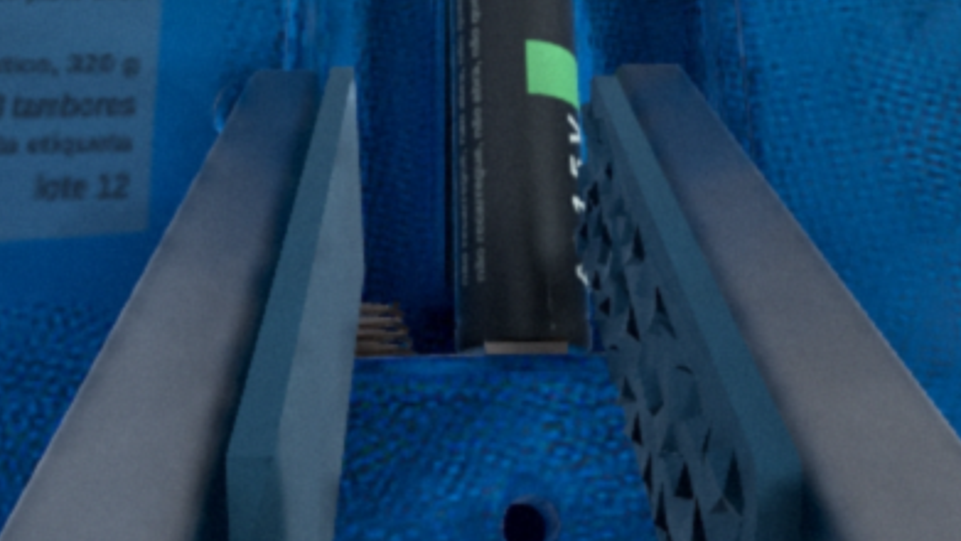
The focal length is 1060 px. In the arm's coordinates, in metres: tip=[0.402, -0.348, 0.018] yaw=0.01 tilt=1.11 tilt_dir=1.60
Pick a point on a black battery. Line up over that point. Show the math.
Black battery: at (512, 97)
Spot straight below the gripper: (470, 267)
Offset right in the picture ≈ 0.004 m
Offset up in the picture ≈ 0.016 m
Picture right, in the arm's axes = (cos(yaw), sin(yaw)) = (cos(0.01), sin(0.01)) = (1.000, 0.010)
Picture up, in the arm's axes = (-sin(yaw), cos(yaw)) = (-0.010, 1.000)
Move = offset right × picture right + offset up × picture up = 0.004 × (1.000, 0.010) + 0.016 × (-0.010, 1.000) = (0.004, 0.016) m
Target = tip + move = (0.402, -0.348) + (0.004, 0.016) = (0.406, -0.332) m
Length of the move = √(0.004² + 0.016²) = 0.016 m
Lined up before the move (within 0.02 m)? 0.016 < 0.02, so yes
